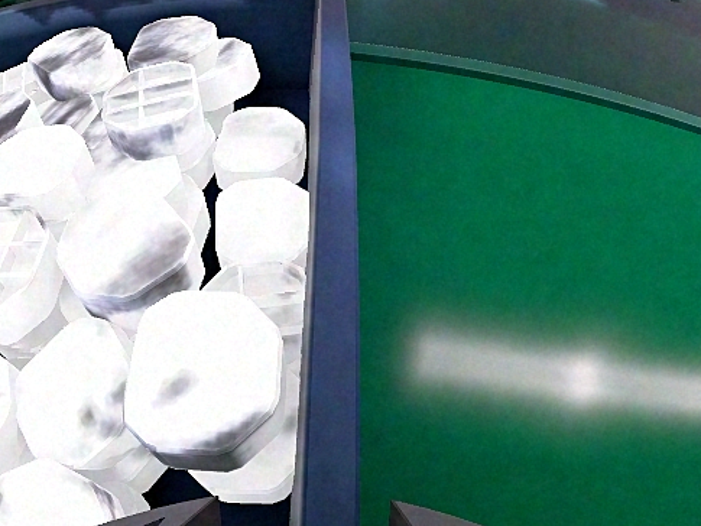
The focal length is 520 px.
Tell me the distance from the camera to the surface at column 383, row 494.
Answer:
16.5 cm
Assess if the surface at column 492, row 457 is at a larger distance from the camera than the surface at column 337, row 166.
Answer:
Yes
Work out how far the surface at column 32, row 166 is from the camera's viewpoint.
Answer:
16.5 cm
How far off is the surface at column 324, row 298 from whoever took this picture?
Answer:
11.8 cm
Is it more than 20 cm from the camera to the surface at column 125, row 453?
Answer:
No
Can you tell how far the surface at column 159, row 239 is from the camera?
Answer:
14.6 cm
